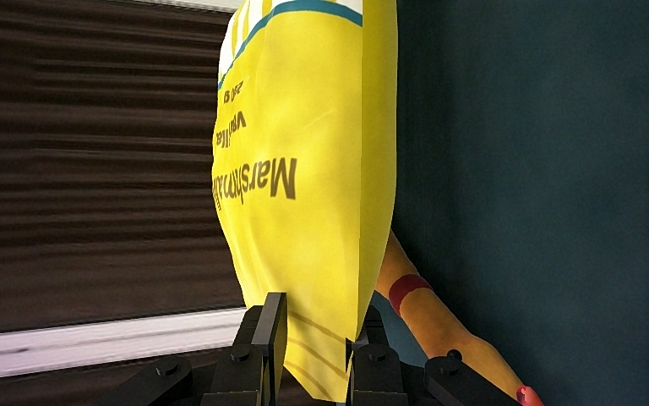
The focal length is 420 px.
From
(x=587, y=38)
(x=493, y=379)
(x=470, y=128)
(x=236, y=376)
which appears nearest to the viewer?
(x=236, y=376)

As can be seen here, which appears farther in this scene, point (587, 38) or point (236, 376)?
point (587, 38)

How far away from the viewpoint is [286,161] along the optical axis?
148 mm

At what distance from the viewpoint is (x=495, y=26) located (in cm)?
17.1

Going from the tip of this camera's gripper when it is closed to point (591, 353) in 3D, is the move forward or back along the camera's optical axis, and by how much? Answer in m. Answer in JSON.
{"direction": "back", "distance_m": 0.018}

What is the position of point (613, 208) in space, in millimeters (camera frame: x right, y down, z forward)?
(88, 2, 128)

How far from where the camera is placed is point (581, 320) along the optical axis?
0.456 feet

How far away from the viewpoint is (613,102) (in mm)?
126

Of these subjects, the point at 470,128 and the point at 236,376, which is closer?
the point at 236,376

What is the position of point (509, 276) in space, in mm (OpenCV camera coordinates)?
(75, 30, 169)

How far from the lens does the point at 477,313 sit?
0.189 m

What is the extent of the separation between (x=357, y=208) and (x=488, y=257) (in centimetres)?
7.7

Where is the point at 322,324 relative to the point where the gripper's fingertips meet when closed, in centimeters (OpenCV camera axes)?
(0.4, -0.5, -1.6)

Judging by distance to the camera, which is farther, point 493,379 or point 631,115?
point 493,379

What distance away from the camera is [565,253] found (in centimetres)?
14.4

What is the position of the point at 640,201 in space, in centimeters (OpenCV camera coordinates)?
(9.1, 0.0, 12.0)

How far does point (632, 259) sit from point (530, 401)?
0.058 meters

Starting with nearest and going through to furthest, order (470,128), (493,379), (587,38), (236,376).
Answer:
1. (236,376)
2. (587,38)
3. (493,379)
4. (470,128)

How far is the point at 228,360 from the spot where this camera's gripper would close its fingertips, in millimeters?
46

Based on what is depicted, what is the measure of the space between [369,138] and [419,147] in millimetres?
90

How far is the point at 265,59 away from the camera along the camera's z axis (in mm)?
164

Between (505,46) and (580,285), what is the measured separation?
0.095 meters

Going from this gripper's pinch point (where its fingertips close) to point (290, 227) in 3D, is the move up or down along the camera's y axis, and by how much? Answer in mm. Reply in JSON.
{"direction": "up", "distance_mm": 36}

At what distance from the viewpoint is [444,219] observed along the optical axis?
20.9 cm

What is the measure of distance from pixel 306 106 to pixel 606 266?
0.110 meters

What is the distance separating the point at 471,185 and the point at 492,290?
4.7cm

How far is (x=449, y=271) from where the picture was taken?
0.207 meters
